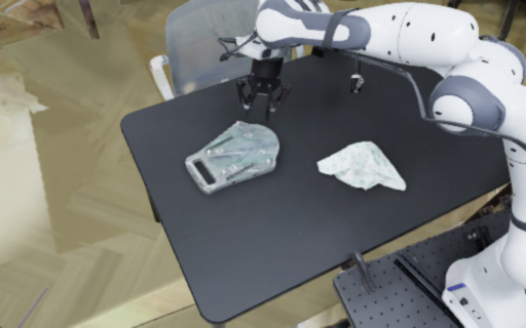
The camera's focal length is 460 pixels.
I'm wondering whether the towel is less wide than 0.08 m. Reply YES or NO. NO
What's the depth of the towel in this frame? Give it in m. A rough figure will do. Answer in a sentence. It's about 1.4 m away.
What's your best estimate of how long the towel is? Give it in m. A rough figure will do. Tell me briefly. About 0.2 m.
